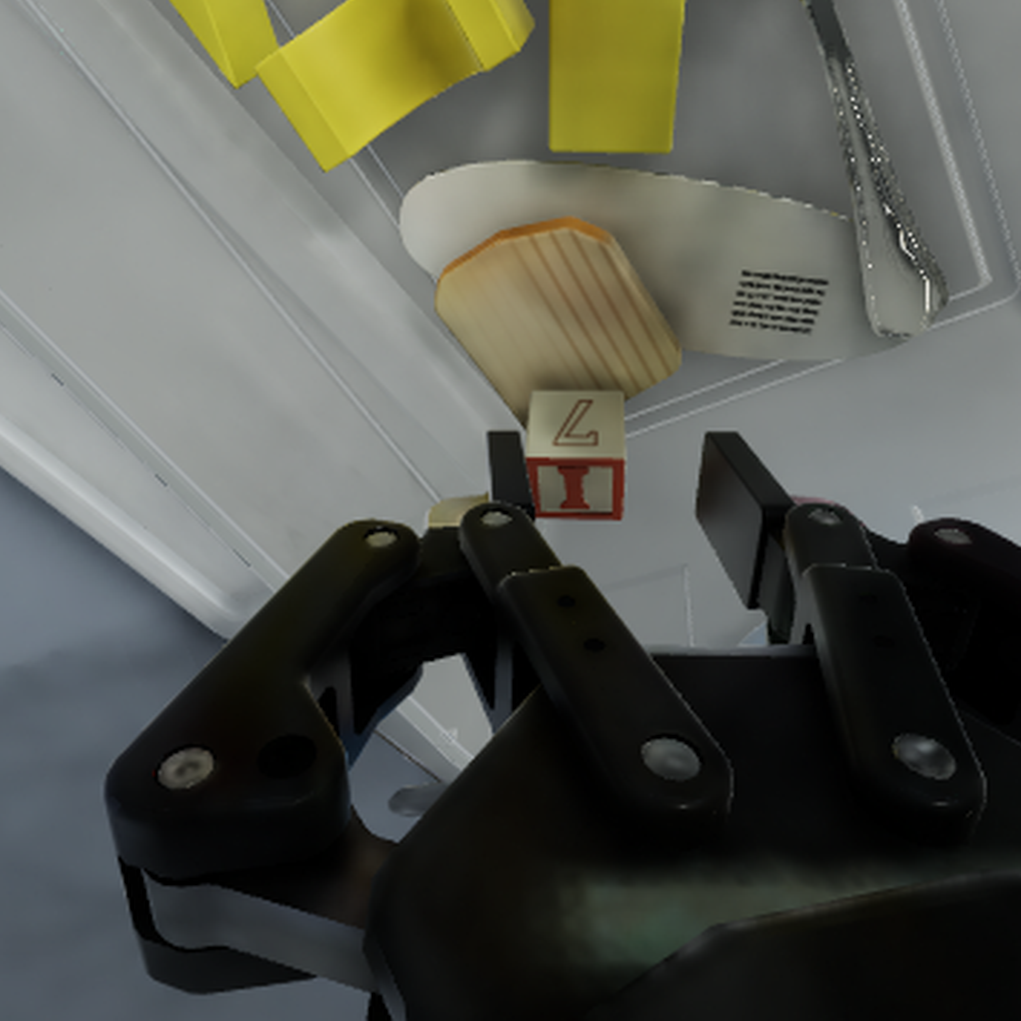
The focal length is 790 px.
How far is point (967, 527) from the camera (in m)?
0.129
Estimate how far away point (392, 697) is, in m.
0.123
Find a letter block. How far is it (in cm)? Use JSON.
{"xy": [591, 447], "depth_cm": 23.7}
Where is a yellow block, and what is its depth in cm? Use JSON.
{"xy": [340, 61], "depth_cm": 19.9}
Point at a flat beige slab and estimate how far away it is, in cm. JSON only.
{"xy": [777, 274], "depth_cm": 22.9}
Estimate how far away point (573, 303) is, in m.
0.237
